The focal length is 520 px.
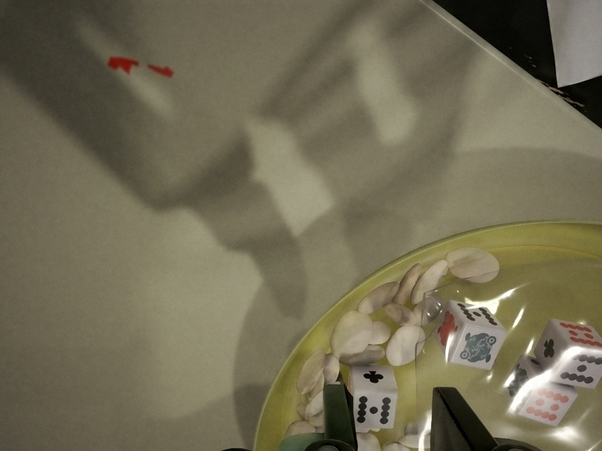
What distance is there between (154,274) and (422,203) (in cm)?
9.5

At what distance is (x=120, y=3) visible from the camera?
0.153 meters

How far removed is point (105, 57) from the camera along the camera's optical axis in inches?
6.22

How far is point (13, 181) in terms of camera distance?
171mm

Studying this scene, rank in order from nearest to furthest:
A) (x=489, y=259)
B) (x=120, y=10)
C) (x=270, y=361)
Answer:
(x=120, y=10), (x=489, y=259), (x=270, y=361)

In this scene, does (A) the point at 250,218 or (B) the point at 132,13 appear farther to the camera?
(A) the point at 250,218

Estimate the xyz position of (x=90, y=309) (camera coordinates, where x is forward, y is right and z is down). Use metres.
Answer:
(0.187, -0.075, 0.030)

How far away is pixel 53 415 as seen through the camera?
20.3 centimetres

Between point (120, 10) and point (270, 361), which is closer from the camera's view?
point (120, 10)

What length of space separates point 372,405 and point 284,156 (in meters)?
0.089

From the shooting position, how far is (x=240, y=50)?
0.515ft

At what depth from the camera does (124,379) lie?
197 millimetres

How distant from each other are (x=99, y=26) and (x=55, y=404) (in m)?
0.140

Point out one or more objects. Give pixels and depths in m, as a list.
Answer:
- white die (375, 401): 0.177 m
- pumpkin seed (343, 340): 0.183 m

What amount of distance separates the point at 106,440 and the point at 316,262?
4.43 inches

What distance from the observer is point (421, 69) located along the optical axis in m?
0.158

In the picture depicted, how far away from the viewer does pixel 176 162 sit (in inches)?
6.64

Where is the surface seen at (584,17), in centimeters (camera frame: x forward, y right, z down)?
(83.3, 45.2, -33.1)
